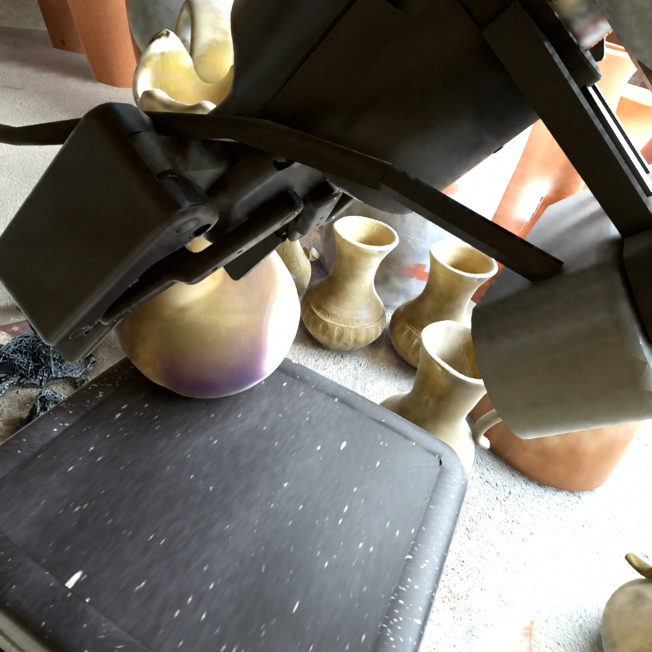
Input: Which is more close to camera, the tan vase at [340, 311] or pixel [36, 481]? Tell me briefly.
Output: Pixel [36, 481].
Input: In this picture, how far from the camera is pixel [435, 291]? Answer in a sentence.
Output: The depth is 0.915 m.
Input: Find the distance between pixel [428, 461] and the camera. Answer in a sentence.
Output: It's roughly 0.442 m from the lens.
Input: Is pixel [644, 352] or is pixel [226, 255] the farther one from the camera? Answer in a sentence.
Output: Pixel [226, 255] lies farther out.
